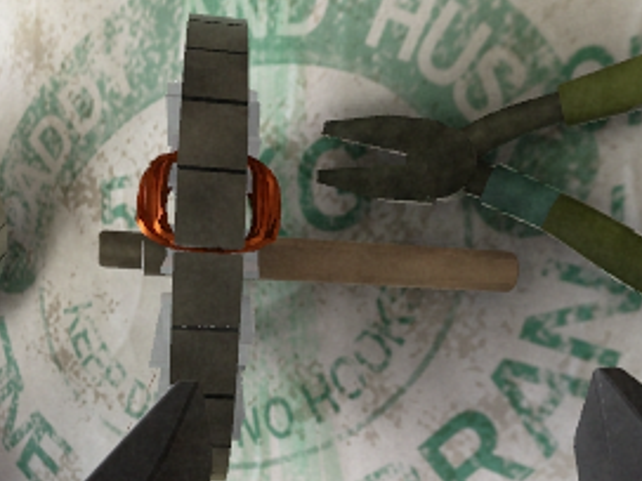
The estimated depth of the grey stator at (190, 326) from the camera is 16 cm.
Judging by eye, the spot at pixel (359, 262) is 22 cm from the camera.
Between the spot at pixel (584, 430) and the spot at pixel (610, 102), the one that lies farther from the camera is the spot at pixel (610, 102).
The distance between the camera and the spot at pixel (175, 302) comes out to 16 cm.
